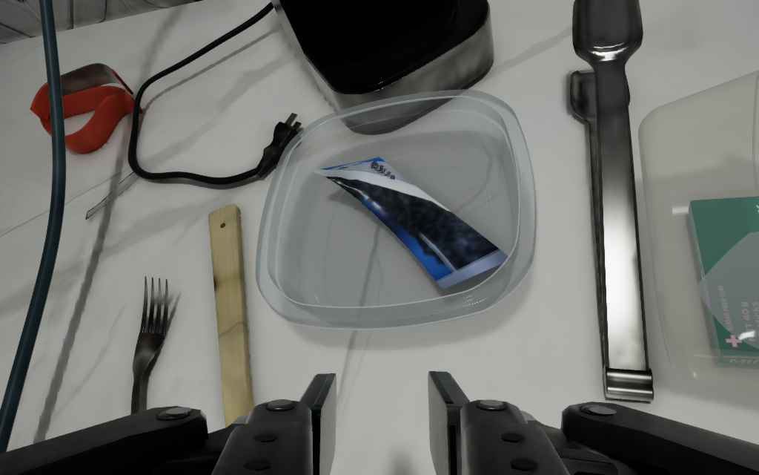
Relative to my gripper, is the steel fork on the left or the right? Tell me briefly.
Left, as far as I can tell.

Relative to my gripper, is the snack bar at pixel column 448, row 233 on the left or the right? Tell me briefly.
Right, as far as I can tell.

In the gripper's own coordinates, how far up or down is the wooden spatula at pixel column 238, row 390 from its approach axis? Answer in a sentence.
In the end effector's frame, the vertical correction needed to align with the wooden spatula at pixel column 238, row 390 is 1.4 inches down.

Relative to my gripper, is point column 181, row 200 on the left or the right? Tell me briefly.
Left, as far as I can tell.

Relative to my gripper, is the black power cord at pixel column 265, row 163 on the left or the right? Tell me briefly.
Left, as far as I can tell.

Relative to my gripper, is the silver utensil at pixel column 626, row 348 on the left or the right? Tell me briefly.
Right, as far as I can tell.

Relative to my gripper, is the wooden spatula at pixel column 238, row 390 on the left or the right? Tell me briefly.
Left, as far as I can tell.

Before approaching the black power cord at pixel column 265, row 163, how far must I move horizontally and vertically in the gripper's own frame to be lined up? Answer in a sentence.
Move the gripper 3.7 inches left and 4.9 inches up.

